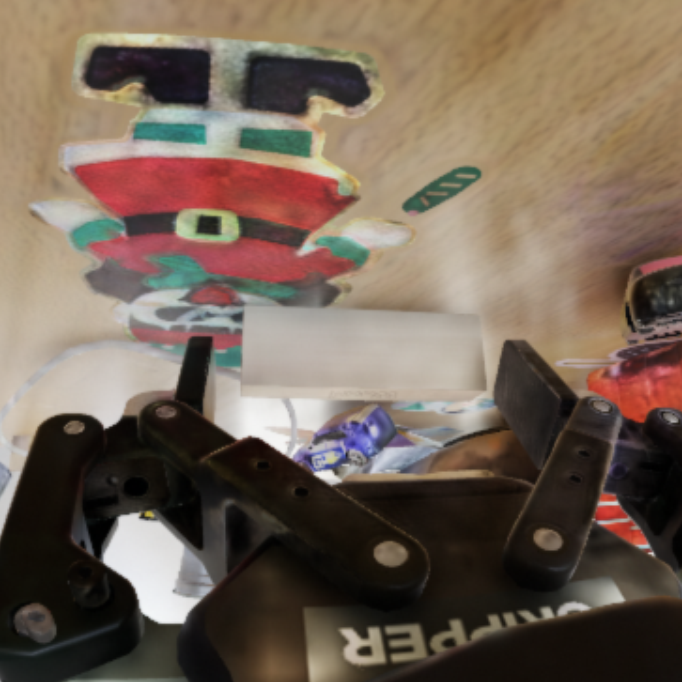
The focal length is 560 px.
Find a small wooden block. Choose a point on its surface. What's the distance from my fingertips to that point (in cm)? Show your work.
Where the fingertips would meet: at (355, 348), depth ≈ 17.3 cm
Small wooden block: at (382, 357), depth ≈ 16.8 cm
Forward = object depth - fingertip depth = 16.8 - 17.3 = -0.5 cm
Right of the fingertips ≈ 0.8 cm
Down from the fingertips ≈ 0.3 cm
Distance = √(forward² + right² + down²) = √((-0.5)² + 0.8² + 0.3²) = 1.0 cm
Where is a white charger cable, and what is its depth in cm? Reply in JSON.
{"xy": [91, 346], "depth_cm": 20.4}
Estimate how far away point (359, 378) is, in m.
0.165
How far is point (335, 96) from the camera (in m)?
0.089
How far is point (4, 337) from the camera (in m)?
0.205
